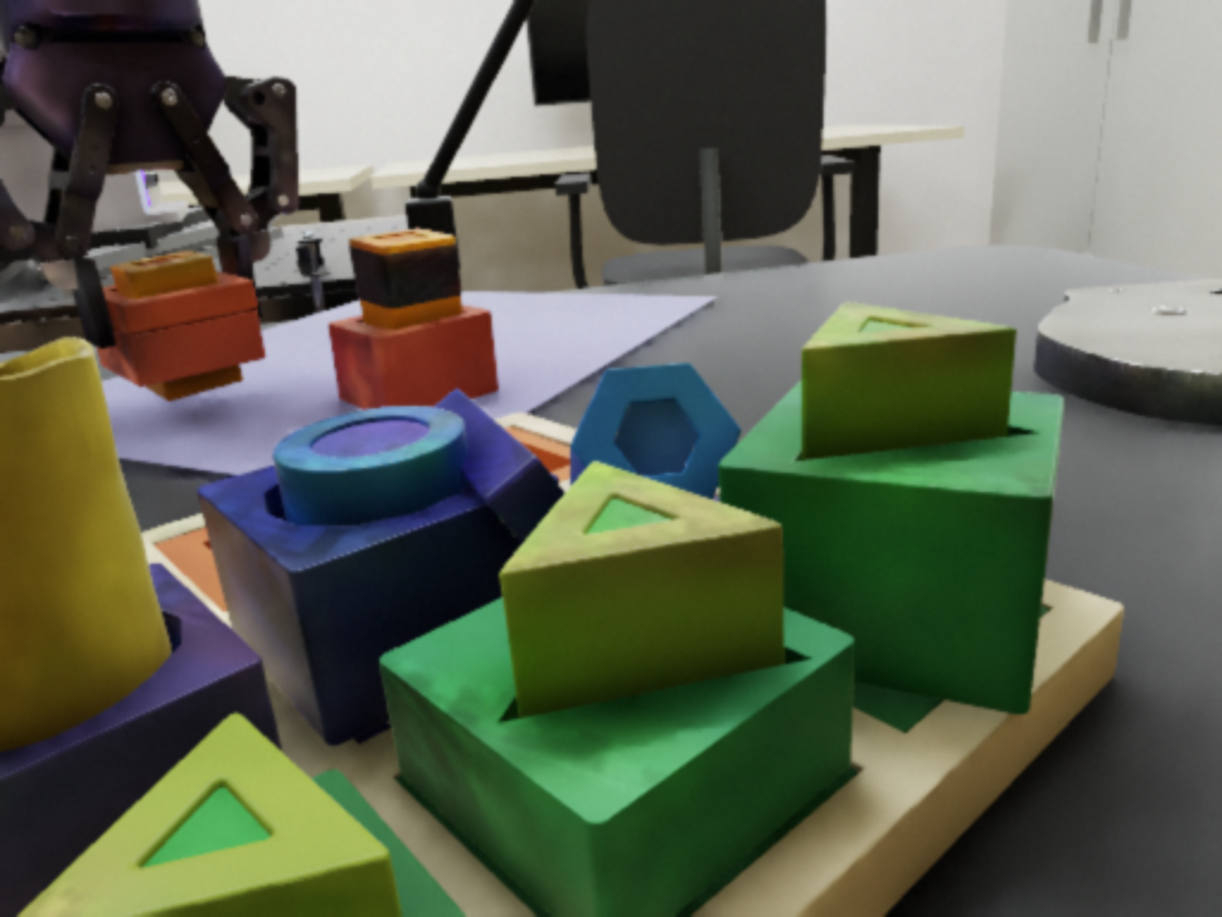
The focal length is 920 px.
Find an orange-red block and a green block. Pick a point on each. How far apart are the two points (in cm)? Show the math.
Orange-red block: pixel (149, 357), depth ≈ 38.3 cm
Green block: pixel (674, 794), depth ≈ 11.7 cm
Gap across the image ≈ 21.8 cm
Depth gap = 38.3 - 11.7 = 26.6 cm
Straight-line distance = √(gap across the image² + depth gap²) = √(21.8² + 26.6²) = 34.4 cm
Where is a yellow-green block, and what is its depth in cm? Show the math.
Pixel: (571, 591)
Edges: (504, 597), (782, 558)
Apparent span = √((782 - 504)² + (597 - 558)²) = 281 px
True span ≈ 4.0 cm
Distance from the camera = focal length · true span / apparent span = 920 · 4.0 / 281 = 13.1 cm
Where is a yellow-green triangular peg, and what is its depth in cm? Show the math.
Pixel: (946, 371)
Edges: (802, 380), (1011, 380)
Apparent span = 1011 - 802 = 209 px
True span ≈ 3.9 cm
Distance from the camera = focal length · true span / apparent span = 920 · 3.9 / 209 = 17.2 cm
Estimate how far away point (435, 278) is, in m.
0.392
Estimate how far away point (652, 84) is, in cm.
178.9
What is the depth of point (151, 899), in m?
0.095
